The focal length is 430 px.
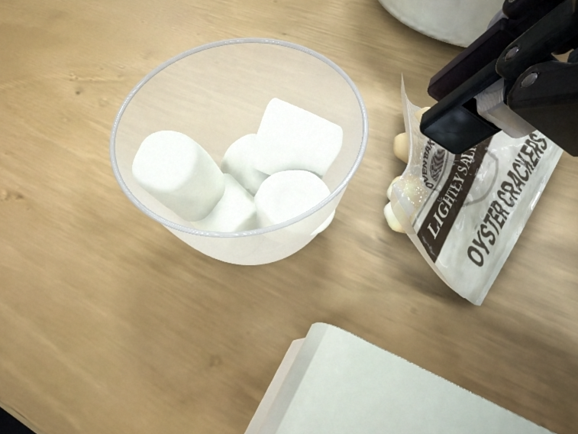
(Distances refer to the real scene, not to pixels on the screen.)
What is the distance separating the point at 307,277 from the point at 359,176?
0.200 ft

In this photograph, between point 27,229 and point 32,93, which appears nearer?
point 27,229

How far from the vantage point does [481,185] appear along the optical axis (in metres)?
0.188

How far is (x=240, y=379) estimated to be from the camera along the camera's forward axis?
171 mm

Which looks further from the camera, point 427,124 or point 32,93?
point 32,93

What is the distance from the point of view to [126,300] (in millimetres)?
190

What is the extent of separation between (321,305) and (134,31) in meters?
0.223

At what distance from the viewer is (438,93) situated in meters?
0.174

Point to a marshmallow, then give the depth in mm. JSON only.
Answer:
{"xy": [153, 170], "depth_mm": 158}

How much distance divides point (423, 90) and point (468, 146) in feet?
0.312

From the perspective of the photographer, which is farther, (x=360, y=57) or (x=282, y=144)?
(x=360, y=57)

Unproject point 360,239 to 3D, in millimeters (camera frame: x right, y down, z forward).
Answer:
(33, 11, 200)

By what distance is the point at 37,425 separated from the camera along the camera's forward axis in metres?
0.166

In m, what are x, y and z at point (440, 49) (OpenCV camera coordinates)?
(0.092, -0.102, 0.262)

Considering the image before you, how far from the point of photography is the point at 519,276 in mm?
187

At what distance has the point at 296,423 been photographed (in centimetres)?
11.0

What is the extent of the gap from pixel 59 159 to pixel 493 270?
0.225 meters

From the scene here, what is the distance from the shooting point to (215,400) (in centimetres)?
16.7
